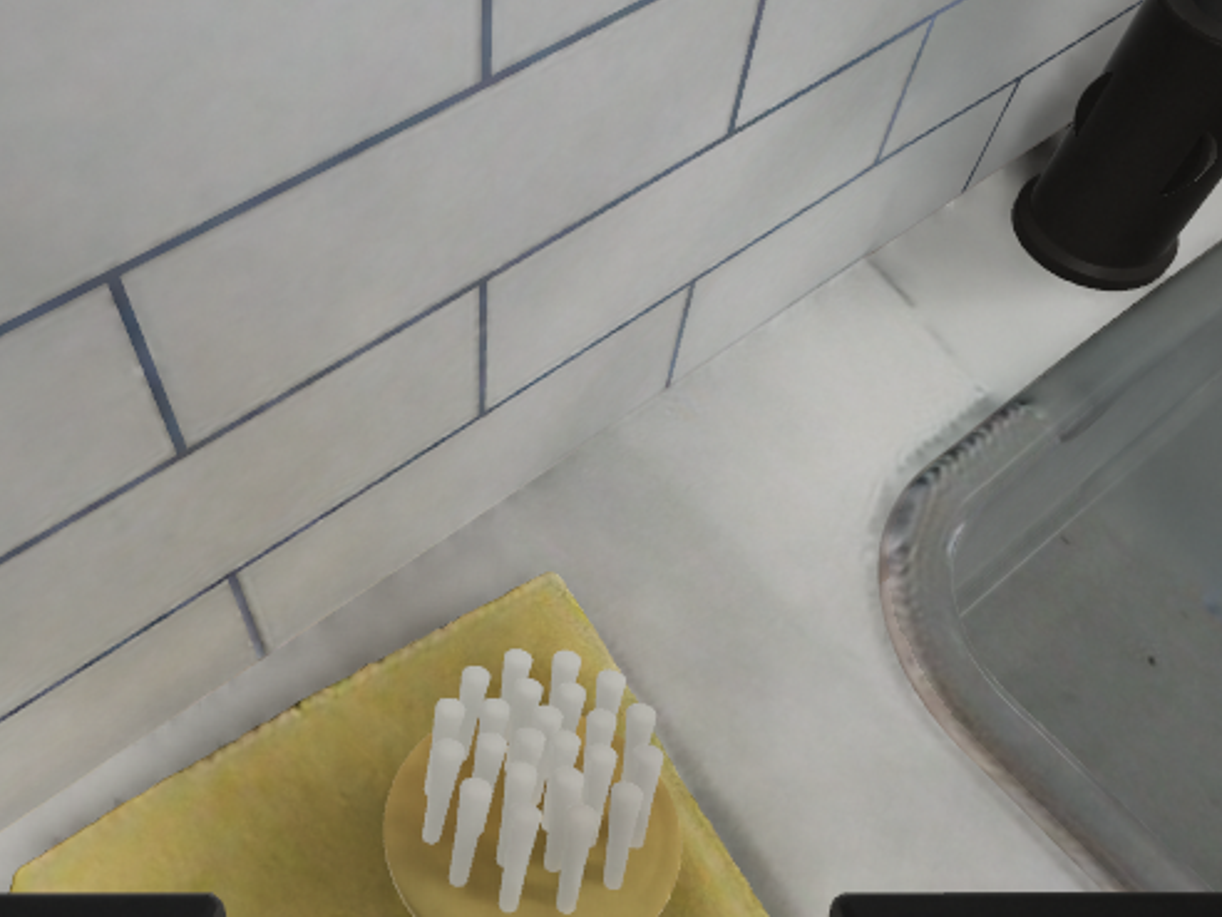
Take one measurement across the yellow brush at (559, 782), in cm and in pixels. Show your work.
Physical size ≈ 3.8 cm
Edge pixels: (392, 782), (665, 782)
Size in pixels = 665 − 392 = 273 px
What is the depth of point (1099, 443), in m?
0.273
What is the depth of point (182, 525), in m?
0.163
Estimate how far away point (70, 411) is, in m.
0.132
